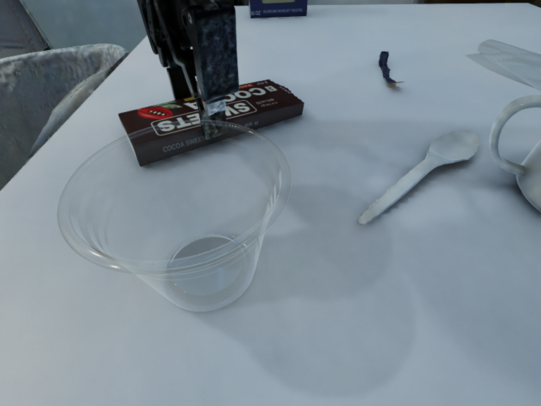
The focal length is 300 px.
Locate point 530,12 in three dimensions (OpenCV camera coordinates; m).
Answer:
(0.510, -0.373, 0.589)

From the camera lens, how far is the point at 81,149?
0.274 m

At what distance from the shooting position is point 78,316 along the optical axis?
0.163 m

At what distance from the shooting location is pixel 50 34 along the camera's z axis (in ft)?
2.569

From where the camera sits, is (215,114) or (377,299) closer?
(377,299)

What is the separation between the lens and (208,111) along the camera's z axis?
0.233 meters

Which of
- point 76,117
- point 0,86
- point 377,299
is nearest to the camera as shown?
point 377,299

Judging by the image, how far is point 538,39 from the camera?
0.475 meters

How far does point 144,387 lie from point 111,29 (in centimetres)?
104.8

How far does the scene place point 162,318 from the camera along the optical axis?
16.2 centimetres

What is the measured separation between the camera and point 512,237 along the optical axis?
198 millimetres

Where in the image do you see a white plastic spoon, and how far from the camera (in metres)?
[467,144], 0.264 metres

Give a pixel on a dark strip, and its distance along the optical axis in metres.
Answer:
[382, 67], 0.398 metres

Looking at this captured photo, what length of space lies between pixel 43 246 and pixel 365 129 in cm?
27.9

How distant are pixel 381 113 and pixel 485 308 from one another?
21.5 centimetres

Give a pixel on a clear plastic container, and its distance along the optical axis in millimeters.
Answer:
[141, 220], 166 millimeters

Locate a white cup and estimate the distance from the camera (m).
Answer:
[533,173], 0.213 m

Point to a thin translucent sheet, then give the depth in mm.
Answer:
(503, 60), 409 mm

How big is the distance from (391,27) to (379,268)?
0.509 meters

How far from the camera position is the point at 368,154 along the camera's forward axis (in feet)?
0.867

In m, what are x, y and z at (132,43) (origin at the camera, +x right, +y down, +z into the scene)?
(-0.429, -0.497, 0.938)

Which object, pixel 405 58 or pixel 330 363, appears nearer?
pixel 330 363
